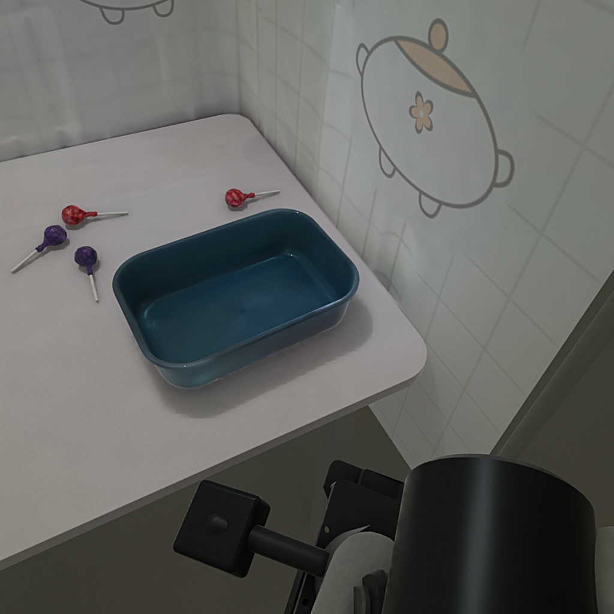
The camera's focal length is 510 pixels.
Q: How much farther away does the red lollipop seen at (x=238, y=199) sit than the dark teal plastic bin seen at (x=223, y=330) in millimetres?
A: Around 132 millimeters
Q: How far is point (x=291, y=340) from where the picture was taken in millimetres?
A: Around 547 millimeters
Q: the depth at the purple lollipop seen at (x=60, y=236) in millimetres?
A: Around 652 millimeters
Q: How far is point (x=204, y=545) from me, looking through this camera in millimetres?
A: Around 281 millimeters
